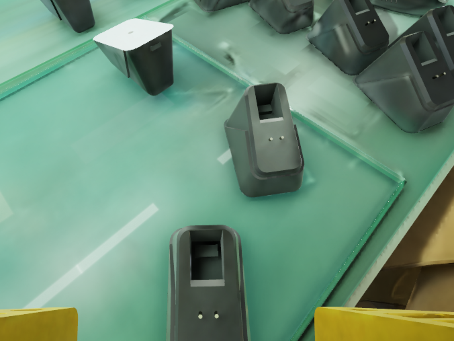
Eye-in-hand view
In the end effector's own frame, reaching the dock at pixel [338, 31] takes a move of 0.12 meters to the right, 0.17 meters up and 0.15 meters forward.
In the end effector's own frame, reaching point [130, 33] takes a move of 0.05 meters to the left, 0.15 meters up and 0.12 meters forward.
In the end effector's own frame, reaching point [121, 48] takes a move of 0.05 meters to the left, 0.13 meters up and 0.10 meters forward.
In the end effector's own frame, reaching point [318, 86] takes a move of 0.10 meters to the right, 0.12 meters up and 0.15 meters forward.
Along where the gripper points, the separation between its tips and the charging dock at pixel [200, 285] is 0.04 meters.
